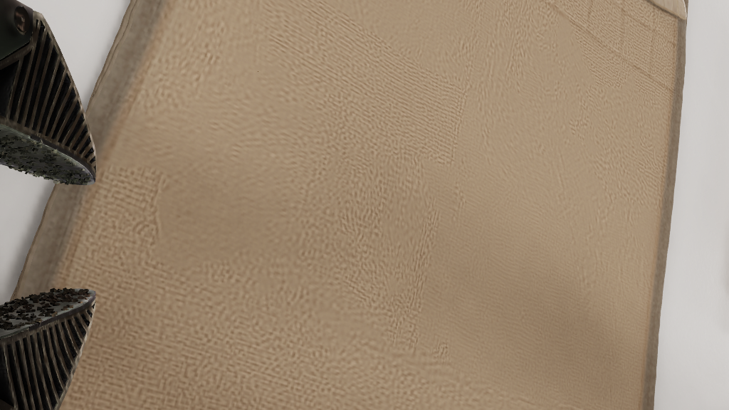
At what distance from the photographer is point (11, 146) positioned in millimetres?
161

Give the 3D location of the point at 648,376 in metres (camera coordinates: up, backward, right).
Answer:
(-0.096, -0.421, 0.159)

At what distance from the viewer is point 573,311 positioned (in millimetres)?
396

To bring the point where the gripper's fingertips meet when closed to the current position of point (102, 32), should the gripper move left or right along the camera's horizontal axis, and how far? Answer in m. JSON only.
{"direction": "left", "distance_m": 0.022}

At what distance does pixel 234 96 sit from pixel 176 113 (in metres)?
0.03

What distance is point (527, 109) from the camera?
403 mm

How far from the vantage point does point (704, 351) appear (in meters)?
0.46

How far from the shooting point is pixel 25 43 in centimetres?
15.1

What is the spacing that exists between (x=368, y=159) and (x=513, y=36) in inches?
4.99

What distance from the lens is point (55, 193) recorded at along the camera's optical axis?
0.26 m

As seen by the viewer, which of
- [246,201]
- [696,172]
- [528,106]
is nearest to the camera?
[246,201]

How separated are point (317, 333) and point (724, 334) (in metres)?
0.30

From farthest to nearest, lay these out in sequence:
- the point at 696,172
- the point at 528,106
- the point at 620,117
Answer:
the point at 696,172 → the point at 620,117 → the point at 528,106

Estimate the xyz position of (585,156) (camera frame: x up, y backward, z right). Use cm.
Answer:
(2.7, -42.4, 12.5)

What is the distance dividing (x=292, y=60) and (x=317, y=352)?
0.407 ft

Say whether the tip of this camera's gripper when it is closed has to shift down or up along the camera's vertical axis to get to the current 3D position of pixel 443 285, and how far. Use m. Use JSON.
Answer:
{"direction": "down", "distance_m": 0.029}

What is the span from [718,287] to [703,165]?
8.1cm

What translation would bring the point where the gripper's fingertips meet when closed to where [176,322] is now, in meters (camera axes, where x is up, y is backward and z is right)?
(-0.035, -0.076, 0.008)

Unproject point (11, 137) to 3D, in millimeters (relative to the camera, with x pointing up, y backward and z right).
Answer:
(13, -149, -70)

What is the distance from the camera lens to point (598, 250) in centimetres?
41.6

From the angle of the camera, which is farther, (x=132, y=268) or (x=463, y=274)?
(x=463, y=274)

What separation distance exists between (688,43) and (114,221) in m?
0.41

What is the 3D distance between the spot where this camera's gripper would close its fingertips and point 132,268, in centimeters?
7.2

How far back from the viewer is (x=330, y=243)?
319mm

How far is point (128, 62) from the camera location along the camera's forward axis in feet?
0.93

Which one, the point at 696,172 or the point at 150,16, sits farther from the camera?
the point at 696,172

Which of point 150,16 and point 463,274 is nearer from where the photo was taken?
point 150,16
